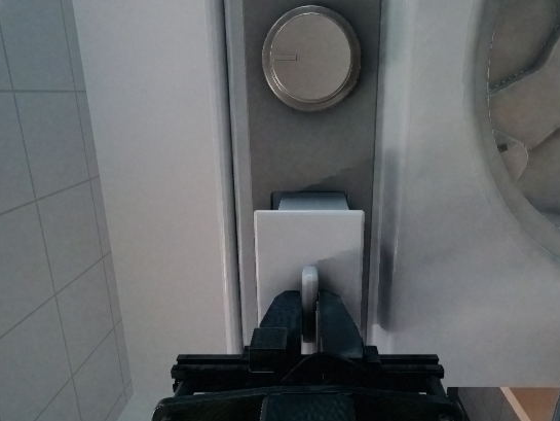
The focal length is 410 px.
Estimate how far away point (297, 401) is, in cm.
12.7
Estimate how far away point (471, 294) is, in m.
0.232
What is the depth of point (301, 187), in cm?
22.9
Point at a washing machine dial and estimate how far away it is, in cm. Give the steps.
Pixel: (328, 66)
Opposite edges: (262, 58), (360, 58)
Apparent size = 360 - 262 = 98 px
True size ≈ 4.9 cm
Distance from the camera = focal length · true size / apparent size = 410 · 4.9 / 98 = 20.5 cm
